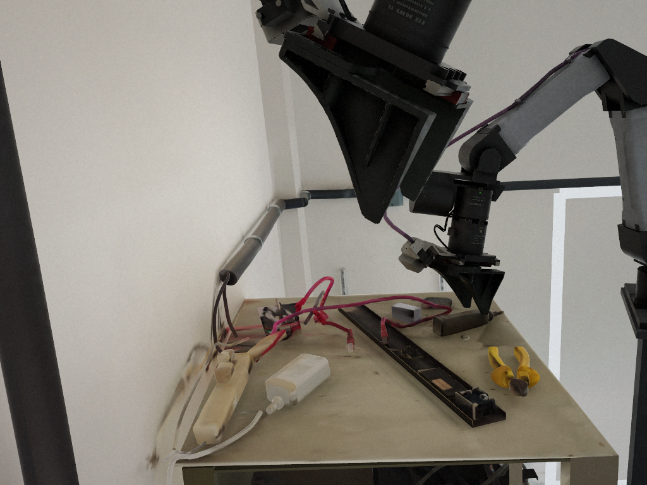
the yellow handled cutting pliers @ (530,377) distance from the long beige strip @ (232,369) - 38.8 cm.
sensor-to-white power adapter @ (298,371) distance - 73.5 cm.
depth offset the yellow handled cutting pliers @ (530,377) relative to pixel (196,441) - 9.6 cm.
Euclidean distance the red cable @ (385,338) to the white power adapter @ (298,371) - 18.2 cm.
the black plastic clip housing @ (471,400) → pixel (384,95) length - 47.5 cm.
